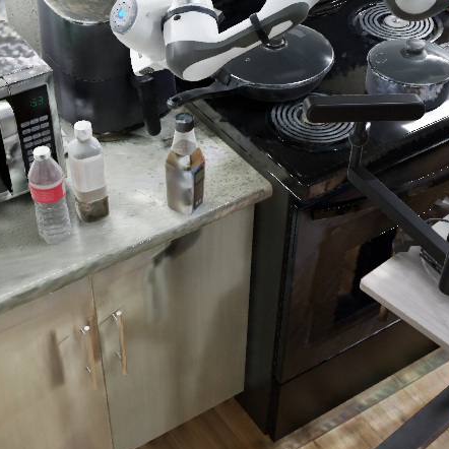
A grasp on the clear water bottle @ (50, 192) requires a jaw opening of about 0.06 metres.
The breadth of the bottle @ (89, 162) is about 0.07 metres.
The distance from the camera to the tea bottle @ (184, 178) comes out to 1.62 metres.
